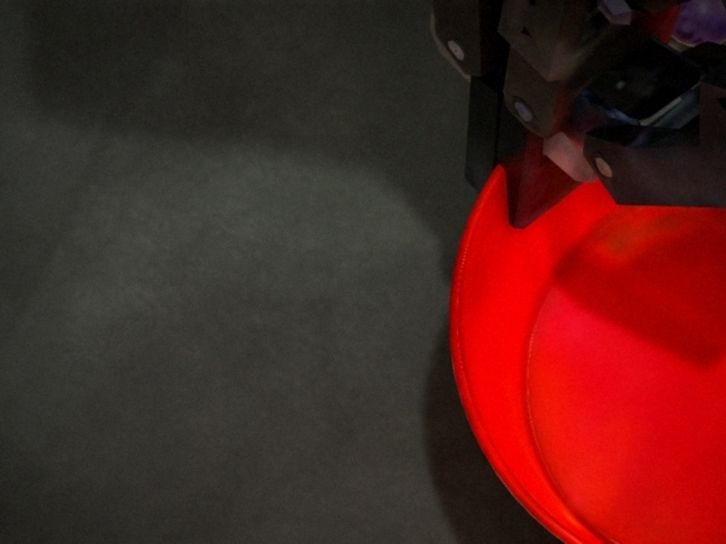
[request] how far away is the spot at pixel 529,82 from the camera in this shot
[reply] About 19.1 inches.
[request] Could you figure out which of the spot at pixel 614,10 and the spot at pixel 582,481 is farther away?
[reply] The spot at pixel 582,481.
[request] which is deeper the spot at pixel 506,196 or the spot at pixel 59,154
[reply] The spot at pixel 59,154.
